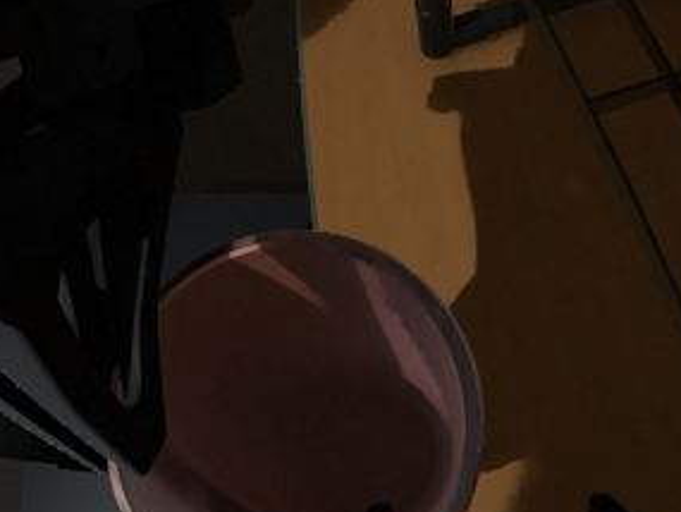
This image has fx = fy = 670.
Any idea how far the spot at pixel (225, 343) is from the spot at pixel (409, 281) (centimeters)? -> 6.5 cm
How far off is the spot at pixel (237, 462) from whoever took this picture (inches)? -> 7.7 in
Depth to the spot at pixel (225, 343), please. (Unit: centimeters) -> 18.3 cm
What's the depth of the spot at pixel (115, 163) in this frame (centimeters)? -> 11.6 cm
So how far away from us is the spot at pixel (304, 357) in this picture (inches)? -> 8.3 in
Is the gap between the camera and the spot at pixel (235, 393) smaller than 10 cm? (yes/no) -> no
